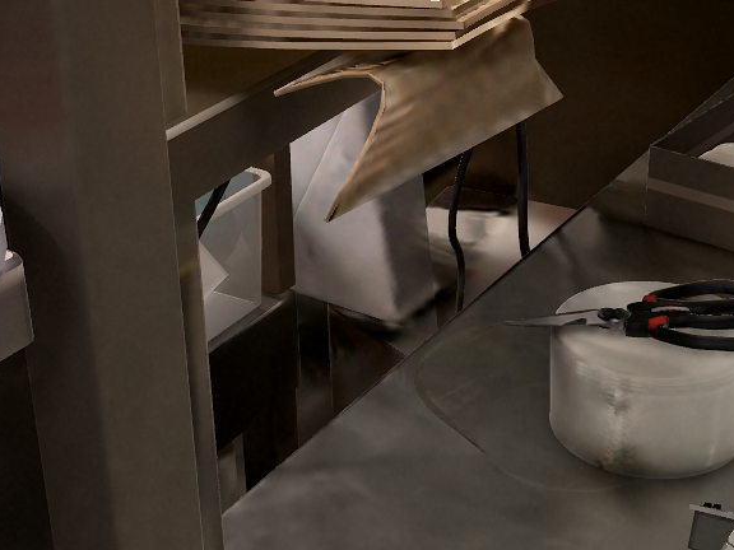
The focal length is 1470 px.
How far is the round whitish container at (644, 368) from me, looking through this camera, in cm?
Answer:
101.3 cm
what depth is the surface at (712, 357) at
(Unit: cm)
Answer:
102.4 cm
Length of the straight line joining the round whitish container at (644, 368) and the surface at (712, 357), in cm?
Answer:
5.2 cm
I want to know how far the surface at (503, 108) is from the camera. (Unit: cm)
Answer:
47.9 cm
Taking depth into account, what's the distance between the surface at (394, 475) and the surface at (65, 548), in cm?
Answer:
63.2 cm
Measured from the camera, is the surface at (388, 504) farther than the surface at (159, 414)?
Answer:
yes
Of the surface at (65, 548) and the surface at (394, 475), which sits deeper in the scene?
Answer:
the surface at (394, 475)
